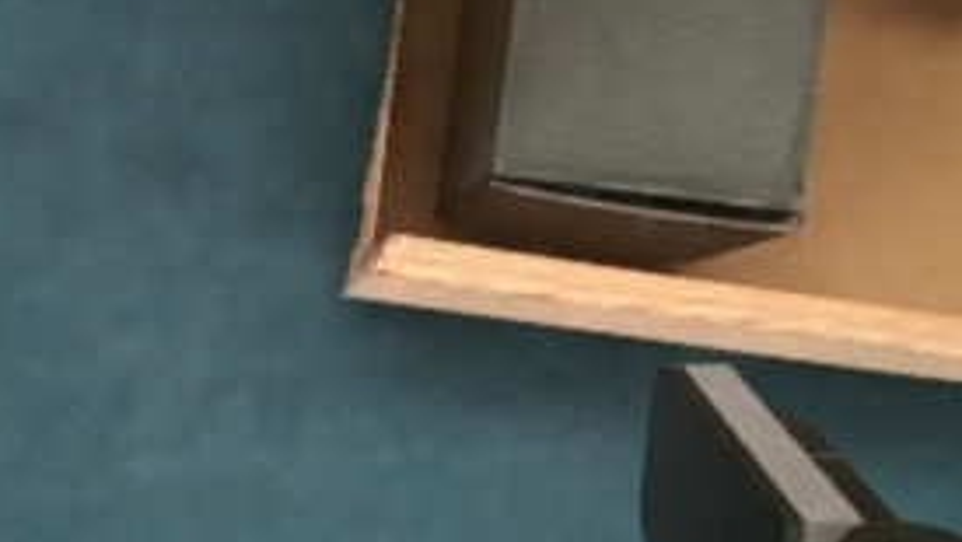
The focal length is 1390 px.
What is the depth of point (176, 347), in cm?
46.0
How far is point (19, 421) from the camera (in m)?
0.455
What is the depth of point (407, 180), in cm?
46.5
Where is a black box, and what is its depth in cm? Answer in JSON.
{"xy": [662, 148], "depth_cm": 37.2}
